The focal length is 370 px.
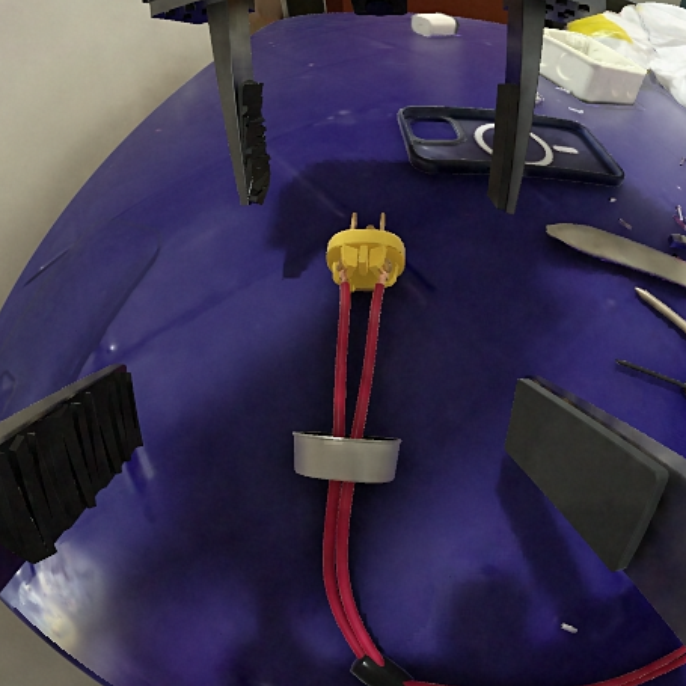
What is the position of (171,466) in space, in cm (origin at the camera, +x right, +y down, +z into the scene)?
(-6.9, 4.9, 13.1)

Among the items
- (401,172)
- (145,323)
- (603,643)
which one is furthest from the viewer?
(401,172)

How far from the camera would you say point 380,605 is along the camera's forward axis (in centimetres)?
10.2

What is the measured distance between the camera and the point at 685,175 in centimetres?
20.1

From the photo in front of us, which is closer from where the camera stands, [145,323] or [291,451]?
[291,451]

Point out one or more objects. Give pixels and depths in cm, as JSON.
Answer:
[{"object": "white junction box", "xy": [576, 67], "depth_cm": 23.3}, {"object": "white plastic bag", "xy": [658, 76], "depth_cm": 28.2}, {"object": "yellow plug", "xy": [361, 252], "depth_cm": 14.1}, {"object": "ring", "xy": [359, 453], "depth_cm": 10.5}, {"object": "wooden handled knife", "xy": [638, 260], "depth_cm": 15.1}]

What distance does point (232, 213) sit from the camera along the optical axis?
0.197m

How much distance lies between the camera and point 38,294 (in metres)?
0.191

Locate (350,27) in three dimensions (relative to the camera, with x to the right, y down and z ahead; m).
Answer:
(0.009, -0.440, 0.387)

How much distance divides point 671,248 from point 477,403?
0.179m

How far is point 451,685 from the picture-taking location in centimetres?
8.4

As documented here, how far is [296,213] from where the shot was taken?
0.626 ft

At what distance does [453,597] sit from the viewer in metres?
0.100

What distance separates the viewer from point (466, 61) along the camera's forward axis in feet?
0.982

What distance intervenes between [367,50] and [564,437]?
1.426ft

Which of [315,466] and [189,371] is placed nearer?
[315,466]

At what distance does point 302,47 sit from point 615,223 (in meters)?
0.398
